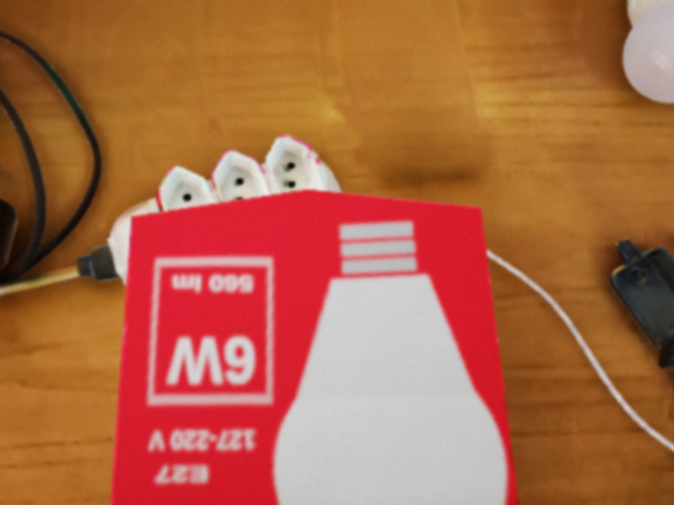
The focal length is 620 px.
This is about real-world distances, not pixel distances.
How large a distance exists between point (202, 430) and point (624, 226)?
29.8 centimetres

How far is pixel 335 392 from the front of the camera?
88mm

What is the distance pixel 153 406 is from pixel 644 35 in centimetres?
32.6

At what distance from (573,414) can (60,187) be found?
281 millimetres

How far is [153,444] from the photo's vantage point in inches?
3.39

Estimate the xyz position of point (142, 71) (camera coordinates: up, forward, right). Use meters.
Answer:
(0.101, 0.342, -0.108)

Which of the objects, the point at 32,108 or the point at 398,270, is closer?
the point at 398,270

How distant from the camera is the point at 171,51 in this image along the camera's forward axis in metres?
0.347

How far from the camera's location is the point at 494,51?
358 millimetres

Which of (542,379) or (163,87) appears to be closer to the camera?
(542,379)

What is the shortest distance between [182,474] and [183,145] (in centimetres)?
26.6

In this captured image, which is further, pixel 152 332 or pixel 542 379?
pixel 542 379

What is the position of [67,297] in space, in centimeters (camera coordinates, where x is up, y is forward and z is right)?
(-2.2, 30.1, -13.3)

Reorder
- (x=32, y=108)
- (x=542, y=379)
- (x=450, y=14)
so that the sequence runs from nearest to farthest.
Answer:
(x=542, y=379)
(x=32, y=108)
(x=450, y=14)

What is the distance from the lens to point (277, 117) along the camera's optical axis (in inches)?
13.28

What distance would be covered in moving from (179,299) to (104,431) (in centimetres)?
22.2

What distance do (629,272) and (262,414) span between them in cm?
27.9

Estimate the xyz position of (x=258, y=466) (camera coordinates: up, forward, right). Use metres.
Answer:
(-0.030, 0.085, -0.011)

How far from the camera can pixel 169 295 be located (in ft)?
0.301

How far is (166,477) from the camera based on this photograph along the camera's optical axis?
8.5cm

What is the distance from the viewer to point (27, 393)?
0.938 feet

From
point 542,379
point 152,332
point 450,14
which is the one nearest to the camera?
point 152,332

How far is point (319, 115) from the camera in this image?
339 millimetres
